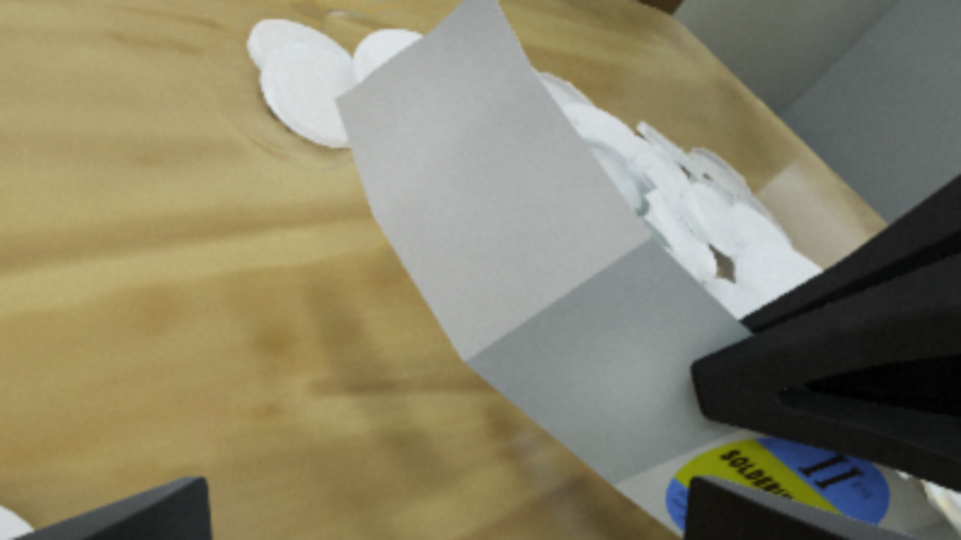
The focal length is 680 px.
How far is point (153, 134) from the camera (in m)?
0.241
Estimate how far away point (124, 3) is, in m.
0.285
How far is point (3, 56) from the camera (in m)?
0.230
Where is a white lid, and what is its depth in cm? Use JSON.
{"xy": [688, 243], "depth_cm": 33.4}
